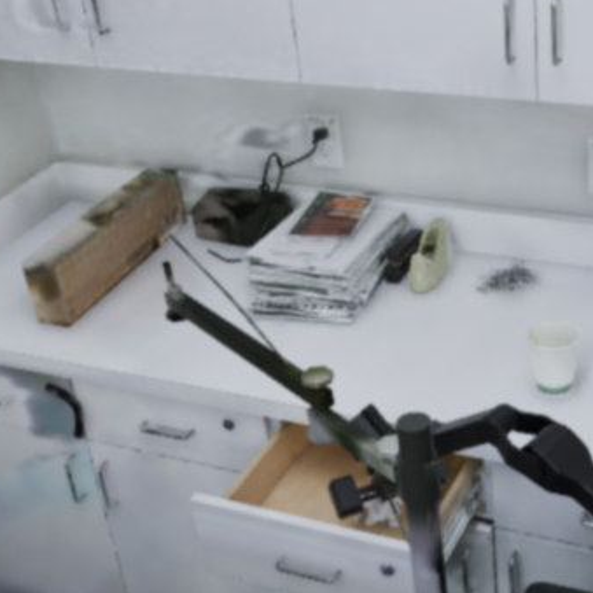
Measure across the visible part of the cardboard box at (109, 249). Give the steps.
True size ≈ 15.4 cm
Endpoints: (80, 216), (130, 272)
Apparent size = sqrt((130 - 80)^2 + (272 - 216)^2) = 75 px
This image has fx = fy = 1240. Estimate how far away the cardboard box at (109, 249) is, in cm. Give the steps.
Distance from the camera = focal length * true size / apparent size = 1240 * 15.4 / 75 = 254.6 cm
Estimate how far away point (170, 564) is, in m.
2.535
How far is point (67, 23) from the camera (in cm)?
227.1
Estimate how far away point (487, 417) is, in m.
1.676
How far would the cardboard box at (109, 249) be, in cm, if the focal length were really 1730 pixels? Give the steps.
Distance from the camera = focal length * true size / apparent size = 1730 * 15.4 / 75 = 355.2 cm
